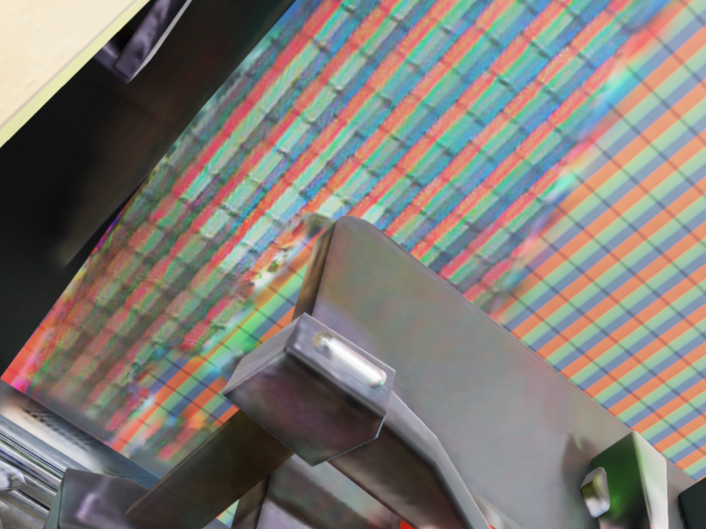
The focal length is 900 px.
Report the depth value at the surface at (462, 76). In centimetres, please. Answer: Roughly 83.8 cm
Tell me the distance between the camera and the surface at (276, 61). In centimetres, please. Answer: Roughly 84.9 cm
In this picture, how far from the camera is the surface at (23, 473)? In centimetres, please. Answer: Roughly 114.3 cm
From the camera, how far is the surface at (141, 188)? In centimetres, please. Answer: Roughly 93.5 cm
